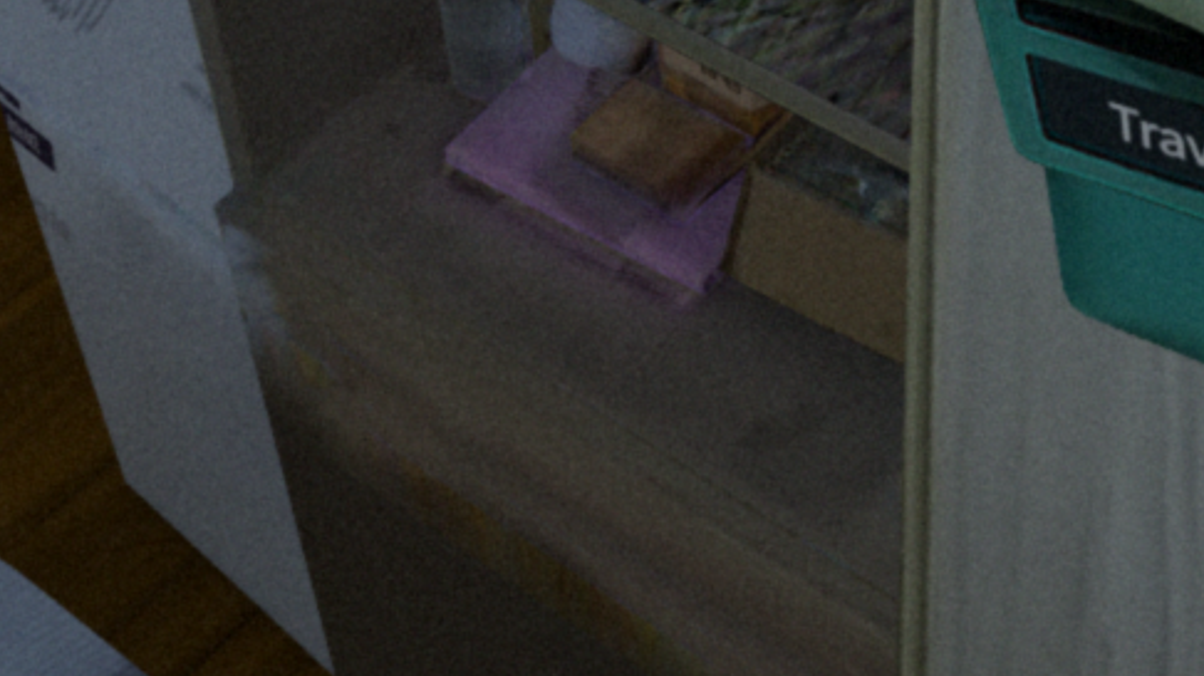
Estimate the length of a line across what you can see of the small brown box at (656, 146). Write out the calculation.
Real size ≈ 5.9 cm
Endpoints: (630, 192), (682, 102)
Size in the image = sqrt((682 - 630)^2 + (192 - 102)^2) = 104 px
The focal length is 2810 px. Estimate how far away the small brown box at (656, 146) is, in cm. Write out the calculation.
Distance = focal length * real size / size in the image = 2810 * 5.9 / 104 = 159.4 cm
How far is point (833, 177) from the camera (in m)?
1.408
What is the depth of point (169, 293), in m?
1.822
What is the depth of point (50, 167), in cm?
185.7
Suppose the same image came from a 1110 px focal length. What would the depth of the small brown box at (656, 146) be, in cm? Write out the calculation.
Distance = focal length * real size / size in the image = 1110 * 5.9 / 104 = 63.0 cm
